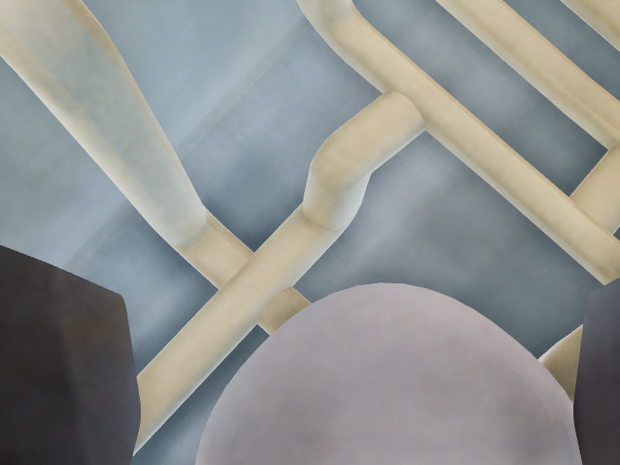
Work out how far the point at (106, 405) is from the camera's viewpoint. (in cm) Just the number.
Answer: 7.6
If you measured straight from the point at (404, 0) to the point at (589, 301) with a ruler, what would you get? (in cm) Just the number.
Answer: 5.2
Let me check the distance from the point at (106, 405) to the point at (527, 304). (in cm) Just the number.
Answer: 5.1
